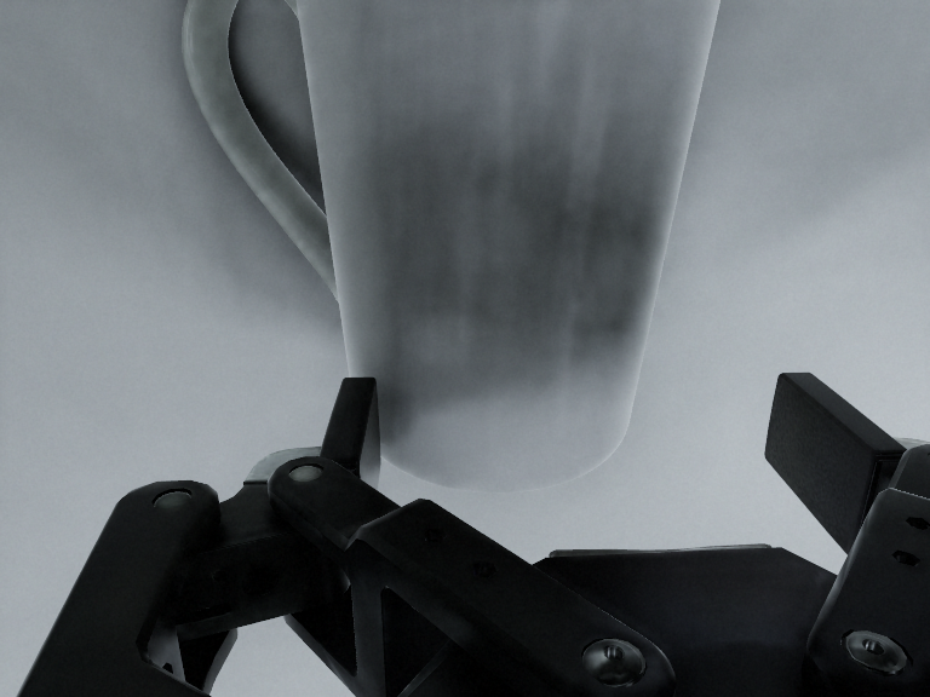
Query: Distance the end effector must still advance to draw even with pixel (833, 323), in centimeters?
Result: 5.1cm
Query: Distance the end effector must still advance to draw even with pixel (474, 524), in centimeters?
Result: 4.9cm
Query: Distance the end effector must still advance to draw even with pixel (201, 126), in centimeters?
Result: 4.5cm
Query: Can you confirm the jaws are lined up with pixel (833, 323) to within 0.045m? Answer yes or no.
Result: No
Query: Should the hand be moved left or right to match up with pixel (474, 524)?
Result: Left
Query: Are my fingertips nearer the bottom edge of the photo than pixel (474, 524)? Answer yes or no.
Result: No
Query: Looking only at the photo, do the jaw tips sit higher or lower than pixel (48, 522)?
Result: Higher
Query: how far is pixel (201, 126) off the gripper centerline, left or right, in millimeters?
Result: 91mm left
